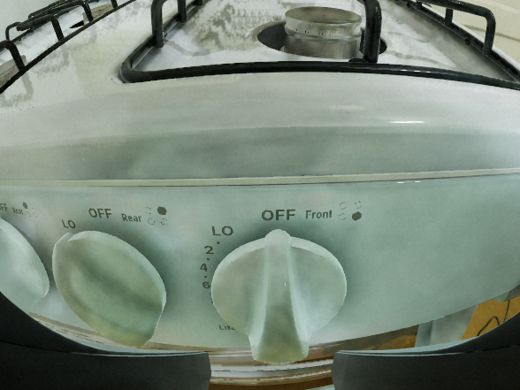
**Question:** Does reaching the spot at pixel (304, 210) mean moving the hand left or right? Format: JSON
**Answer:** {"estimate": "right"}

**Question:** What advance is still needed to bring the fingertips level with the spot at pixel (310, 289) (centimetres)? Format: JSON
**Answer:** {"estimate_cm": 1.3}

**Question:** Left/right offset of the spot at pixel (310, 289) with respect to the end effector (centimetres)? Format: JSON Use signs: + is left.
**Answer:** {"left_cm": -1.4}

**Question:** Work out how far the gripper fingertips are from the spot at pixel (195, 98). (in centimetres) Format: JSON
**Answer:** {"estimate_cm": 9.5}

**Question:** In the direction the gripper is pointing, how far off is the spot at pixel (304, 210) (centimetres)? Format: JSON
**Answer:** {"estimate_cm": 2.3}

**Question:** image from the wrist: is it up or down to get on the spot at pixel (310, 289)
Format: JSON
**Answer:** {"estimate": "up"}

